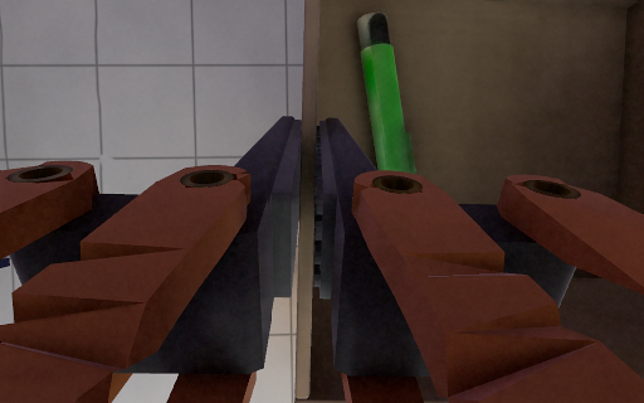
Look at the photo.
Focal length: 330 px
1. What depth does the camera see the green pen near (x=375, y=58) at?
Around 20.1 cm.
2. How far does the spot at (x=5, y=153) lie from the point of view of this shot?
Looks like 119.0 cm.
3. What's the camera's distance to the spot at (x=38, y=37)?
118.0 cm.
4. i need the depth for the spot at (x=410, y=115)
Roughly 22.1 cm from the viewpoint.
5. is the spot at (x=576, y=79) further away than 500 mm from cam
no
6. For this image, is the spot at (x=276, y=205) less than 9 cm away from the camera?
yes
